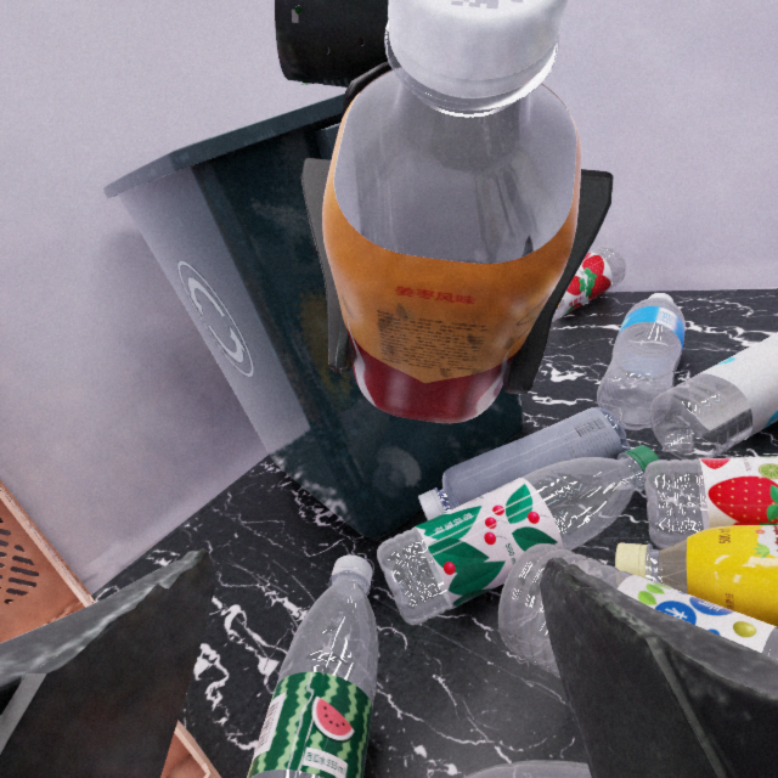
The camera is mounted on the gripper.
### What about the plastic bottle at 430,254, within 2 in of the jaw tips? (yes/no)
No.

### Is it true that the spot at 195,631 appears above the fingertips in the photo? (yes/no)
No.

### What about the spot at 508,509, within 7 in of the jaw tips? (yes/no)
No.

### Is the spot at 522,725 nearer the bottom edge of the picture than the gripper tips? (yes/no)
Yes.

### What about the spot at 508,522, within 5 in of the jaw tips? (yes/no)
No.

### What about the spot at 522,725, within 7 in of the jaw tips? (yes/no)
No.

